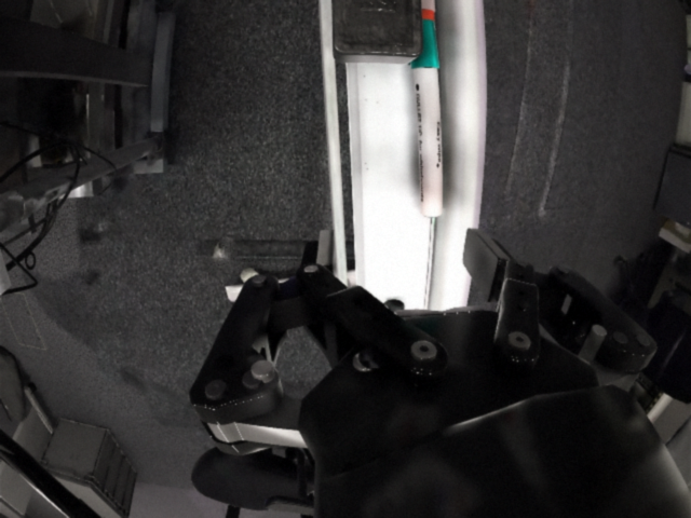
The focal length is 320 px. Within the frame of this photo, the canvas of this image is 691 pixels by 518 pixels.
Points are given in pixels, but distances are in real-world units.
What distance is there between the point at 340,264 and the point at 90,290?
1.00 metres

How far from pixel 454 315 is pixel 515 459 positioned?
2.59 inches

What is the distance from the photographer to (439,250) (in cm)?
25.4

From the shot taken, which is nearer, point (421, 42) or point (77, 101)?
point (421, 42)

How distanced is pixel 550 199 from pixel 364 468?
1476 mm

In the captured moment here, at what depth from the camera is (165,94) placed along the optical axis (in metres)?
0.70

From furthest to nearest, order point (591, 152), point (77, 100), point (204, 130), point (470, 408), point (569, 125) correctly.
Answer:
point (591, 152) > point (569, 125) > point (204, 130) > point (77, 100) > point (470, 408)

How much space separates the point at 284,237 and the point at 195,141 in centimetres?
42.6

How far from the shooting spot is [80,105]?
0.44 meters

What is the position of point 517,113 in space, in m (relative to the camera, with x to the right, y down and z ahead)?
(0.644, -0.543, 0.987)

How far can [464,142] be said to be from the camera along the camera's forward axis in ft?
0.64

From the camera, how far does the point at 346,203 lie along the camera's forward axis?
1030 millimetres

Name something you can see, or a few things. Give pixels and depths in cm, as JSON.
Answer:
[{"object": "white marker", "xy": [433, 137], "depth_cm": 19.5}]

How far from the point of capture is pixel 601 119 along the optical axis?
41.34 inches

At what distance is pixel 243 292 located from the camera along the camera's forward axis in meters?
0.10

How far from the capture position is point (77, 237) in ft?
2.87

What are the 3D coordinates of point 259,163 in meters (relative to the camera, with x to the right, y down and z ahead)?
(-0.262, -0.292, 0.919)

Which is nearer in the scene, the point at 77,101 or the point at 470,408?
the point at 470,408
